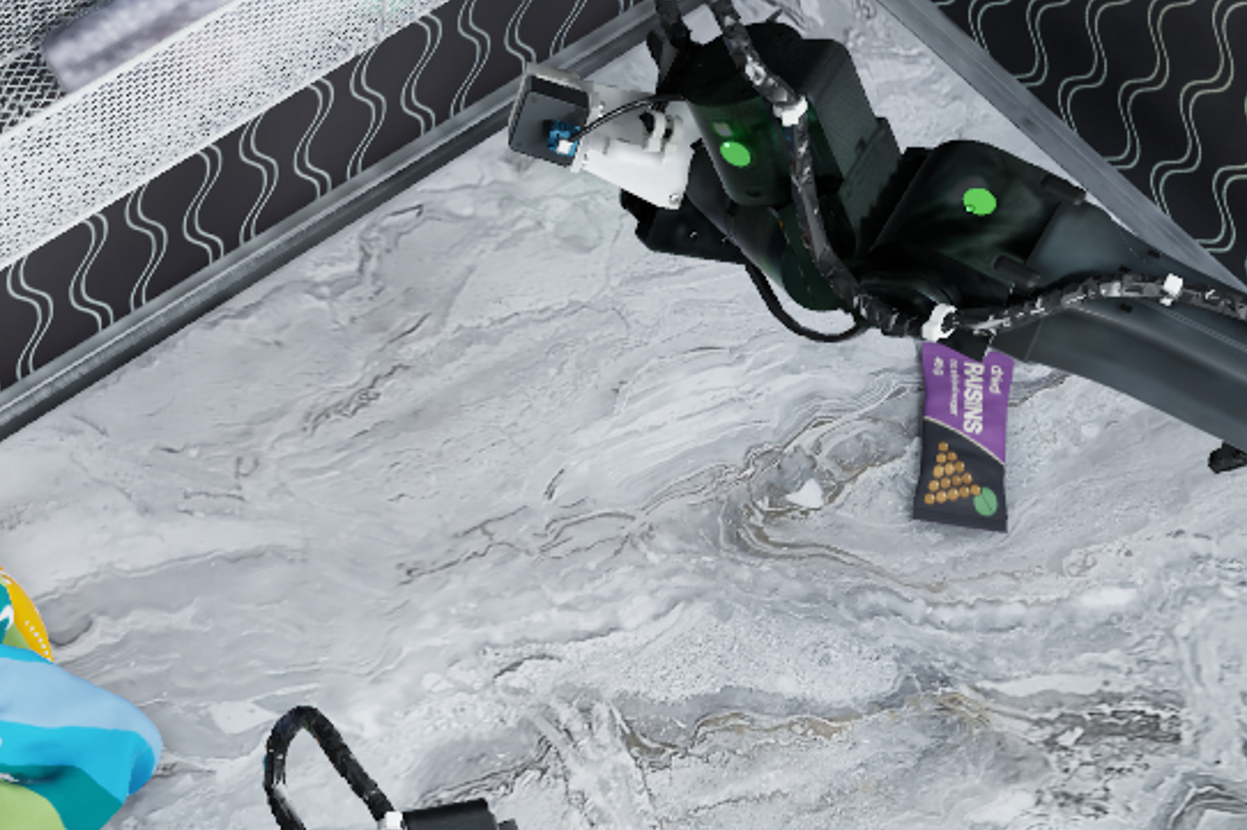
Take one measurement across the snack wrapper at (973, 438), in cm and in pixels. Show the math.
Actual size ~ 4.7 cm
Edge pixels: (922, 435), (1004, 440)
Apparent size = sqrt((1004 - 922)**2 + (440 - 435)**2) = 82 px
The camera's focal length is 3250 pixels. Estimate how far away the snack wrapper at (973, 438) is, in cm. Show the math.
Depth = focal length * actual size / apparent size = 3250 * 4.7 / 82 = 186.3 cm
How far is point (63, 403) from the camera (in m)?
1.844
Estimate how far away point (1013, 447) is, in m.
1.876
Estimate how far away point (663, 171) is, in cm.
151.6
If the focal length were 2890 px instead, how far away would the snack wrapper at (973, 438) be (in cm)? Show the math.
Depth = focal length * actual size / apparent size = 2890 * 4.7 / 82 = 165.6 cm
